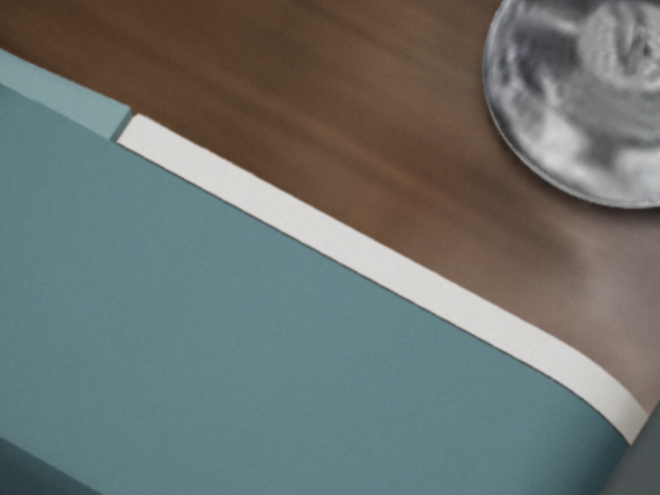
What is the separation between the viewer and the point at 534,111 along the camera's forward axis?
0.920 m

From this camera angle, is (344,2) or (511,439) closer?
(511,439)

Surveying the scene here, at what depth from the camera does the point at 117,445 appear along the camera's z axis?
72.6 centimetres

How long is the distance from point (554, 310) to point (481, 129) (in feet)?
0.211

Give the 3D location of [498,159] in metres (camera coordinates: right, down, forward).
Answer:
(0.053, -0.028, 0.922)

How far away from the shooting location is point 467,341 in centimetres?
73.8

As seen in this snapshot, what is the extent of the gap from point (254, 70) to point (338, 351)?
214 millimetres

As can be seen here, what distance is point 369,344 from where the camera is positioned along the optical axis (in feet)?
2.417

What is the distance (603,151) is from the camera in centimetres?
91.3

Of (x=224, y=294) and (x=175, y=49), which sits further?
(x=175, y=49)

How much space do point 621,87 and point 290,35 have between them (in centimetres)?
10.7

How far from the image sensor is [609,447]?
0.740m

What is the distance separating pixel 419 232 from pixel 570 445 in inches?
7.48

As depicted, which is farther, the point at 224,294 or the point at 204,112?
the point at 204,112

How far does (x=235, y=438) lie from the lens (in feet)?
2.385

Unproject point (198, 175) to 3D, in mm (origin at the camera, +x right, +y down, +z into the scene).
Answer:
(-34, -19, 753)

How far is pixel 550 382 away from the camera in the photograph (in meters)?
0.734
